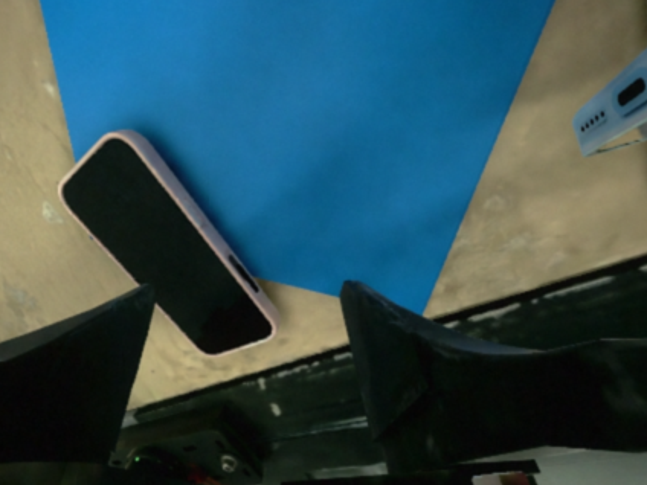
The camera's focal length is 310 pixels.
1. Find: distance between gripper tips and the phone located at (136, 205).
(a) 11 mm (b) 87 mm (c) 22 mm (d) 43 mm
b
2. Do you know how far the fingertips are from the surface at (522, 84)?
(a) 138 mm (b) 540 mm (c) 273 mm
a
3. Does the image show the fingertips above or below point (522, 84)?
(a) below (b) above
a
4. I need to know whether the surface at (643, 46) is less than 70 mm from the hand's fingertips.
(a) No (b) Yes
a
